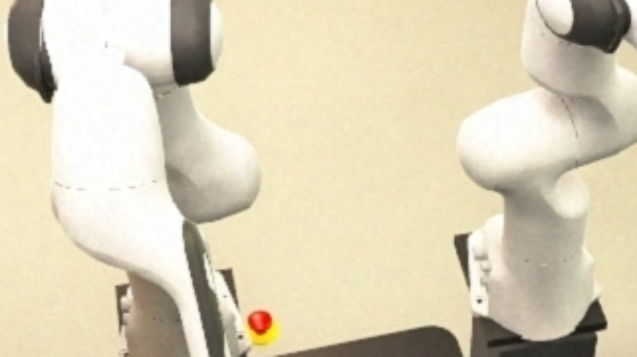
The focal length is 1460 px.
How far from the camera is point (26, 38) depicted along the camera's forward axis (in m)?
1.45

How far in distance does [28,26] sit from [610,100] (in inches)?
27.56

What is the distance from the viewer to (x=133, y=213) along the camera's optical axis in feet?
4.62

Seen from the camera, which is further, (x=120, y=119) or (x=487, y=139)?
(x=487, y=139)

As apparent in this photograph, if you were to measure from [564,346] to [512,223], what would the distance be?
234 millimetres

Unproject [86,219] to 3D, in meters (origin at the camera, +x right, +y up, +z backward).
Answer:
(-0.223, -0.039, -1.406)

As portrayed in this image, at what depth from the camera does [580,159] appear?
180.1cm

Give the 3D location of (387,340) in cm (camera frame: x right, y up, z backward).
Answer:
(13.1, -30.5, -274.9)

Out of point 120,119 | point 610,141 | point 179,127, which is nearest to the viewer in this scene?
point 120,119

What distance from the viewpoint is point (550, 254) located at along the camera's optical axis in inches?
75.32

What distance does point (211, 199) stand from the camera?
5.712 ft

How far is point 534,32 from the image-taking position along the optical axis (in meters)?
1.67

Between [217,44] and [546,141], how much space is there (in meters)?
0.49

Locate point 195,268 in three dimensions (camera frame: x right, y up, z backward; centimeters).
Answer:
(-12.1, -8.9, -144.0)

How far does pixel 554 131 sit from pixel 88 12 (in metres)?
0.62

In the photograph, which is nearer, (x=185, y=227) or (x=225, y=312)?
(x=185, y=227)

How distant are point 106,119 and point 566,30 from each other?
1.578 ft

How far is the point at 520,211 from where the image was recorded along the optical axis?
1.86m

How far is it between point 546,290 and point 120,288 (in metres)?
0.61

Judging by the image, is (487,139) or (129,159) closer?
(129,159)

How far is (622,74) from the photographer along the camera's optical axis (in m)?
1.78

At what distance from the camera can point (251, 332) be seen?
251.5 cm

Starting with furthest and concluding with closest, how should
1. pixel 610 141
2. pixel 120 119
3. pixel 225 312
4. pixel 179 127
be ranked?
pixel 225 312 → pixel 610 141 → pixel 179 127 → pixel 120 119
